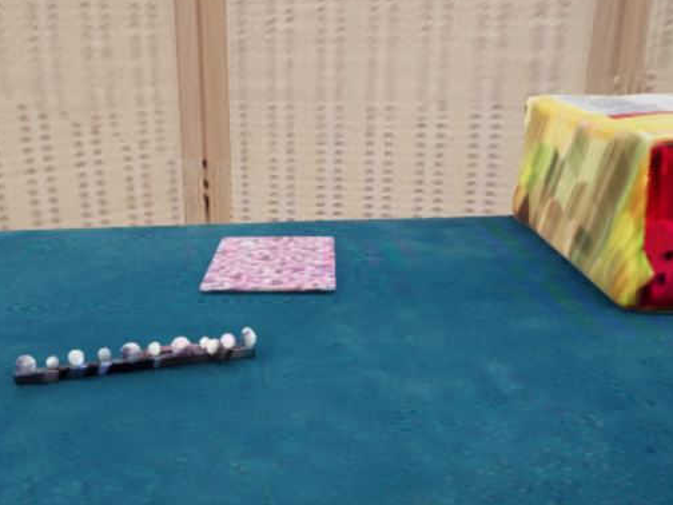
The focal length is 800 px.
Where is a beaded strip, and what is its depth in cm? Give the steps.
Position in the image: (226, 344)
Edges: (14, 371), (256, 341)
Size in the image = √((256 − 14)² + (371 − 341)²) = 244 px
Physical size ≈ 7.8 cm
Distance from the camera = focal length × physical size / size in the image = 800 × 7.8 / 244 = 25.6 cm
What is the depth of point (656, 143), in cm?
27.9
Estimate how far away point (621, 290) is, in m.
0.30
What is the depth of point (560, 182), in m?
0.37
